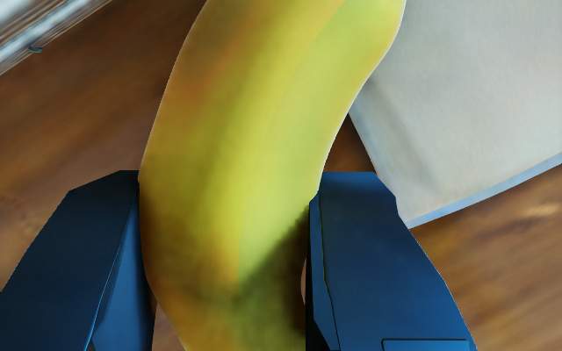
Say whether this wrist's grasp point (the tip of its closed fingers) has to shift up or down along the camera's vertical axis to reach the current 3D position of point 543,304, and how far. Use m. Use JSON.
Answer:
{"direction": "down", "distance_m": 0.024}

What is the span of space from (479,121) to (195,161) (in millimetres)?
79

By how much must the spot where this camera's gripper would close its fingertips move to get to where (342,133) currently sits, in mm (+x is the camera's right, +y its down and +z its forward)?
(23, -18, 37)

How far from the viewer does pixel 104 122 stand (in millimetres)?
149

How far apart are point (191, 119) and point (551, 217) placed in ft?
0.328

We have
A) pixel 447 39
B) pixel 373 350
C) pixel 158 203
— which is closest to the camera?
pixel 373 350

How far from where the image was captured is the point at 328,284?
3.22 inches

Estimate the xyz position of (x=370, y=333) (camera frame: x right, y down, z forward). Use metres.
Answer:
(0.011, 0.019, 0.075)

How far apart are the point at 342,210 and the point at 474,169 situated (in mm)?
62

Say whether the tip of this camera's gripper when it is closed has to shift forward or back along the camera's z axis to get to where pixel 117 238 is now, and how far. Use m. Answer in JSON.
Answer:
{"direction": "back", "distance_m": 0.024}

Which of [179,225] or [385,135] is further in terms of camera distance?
[385,135]

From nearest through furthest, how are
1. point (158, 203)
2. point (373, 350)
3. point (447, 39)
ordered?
point (373, 350) < point (158, 203) < point (447, 39)

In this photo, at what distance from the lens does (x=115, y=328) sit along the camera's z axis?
81mm

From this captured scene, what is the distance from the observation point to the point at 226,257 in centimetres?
9.0

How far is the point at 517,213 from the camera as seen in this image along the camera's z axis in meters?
0.150

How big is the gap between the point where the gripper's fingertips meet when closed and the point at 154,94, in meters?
0.051

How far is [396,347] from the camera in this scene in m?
0.073

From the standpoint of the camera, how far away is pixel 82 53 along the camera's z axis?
146mm

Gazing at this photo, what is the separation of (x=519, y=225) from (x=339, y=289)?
0.086 meters

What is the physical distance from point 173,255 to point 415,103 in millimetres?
73

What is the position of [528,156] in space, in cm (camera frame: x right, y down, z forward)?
(5.7, -0.4, 14.3)

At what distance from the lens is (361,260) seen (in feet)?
0.280

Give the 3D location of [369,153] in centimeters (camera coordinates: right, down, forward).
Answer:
(2.1, -0.5, 14.5)

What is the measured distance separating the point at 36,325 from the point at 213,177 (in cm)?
3.0

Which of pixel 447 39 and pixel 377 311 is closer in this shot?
pixel 377 311

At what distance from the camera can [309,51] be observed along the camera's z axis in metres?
0.086

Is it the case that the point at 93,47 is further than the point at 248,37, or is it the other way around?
the point at 93,47
